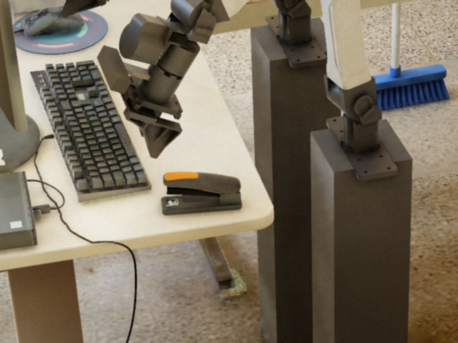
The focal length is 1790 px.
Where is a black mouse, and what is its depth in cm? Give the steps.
Pixel: (42, 22)
Edges: (23, 23), (82, 17)
Apparent size = √((82 − 23)² + (23 − 17)²) = 59 px
Real size ≈ 11.5 cm
Depth = focal length × real size ÷ apparent size = 1790 × 11.5 ÷ 59 = 348.9 cm
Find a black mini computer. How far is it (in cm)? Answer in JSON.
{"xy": [8, 205], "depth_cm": 291.7}
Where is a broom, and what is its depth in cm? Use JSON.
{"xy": [430, 79], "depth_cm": 458.6}
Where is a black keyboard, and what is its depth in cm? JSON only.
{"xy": [90, 129], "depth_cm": 311.5}
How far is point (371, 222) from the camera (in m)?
3.10
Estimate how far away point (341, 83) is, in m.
2.98
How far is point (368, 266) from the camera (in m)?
3.16
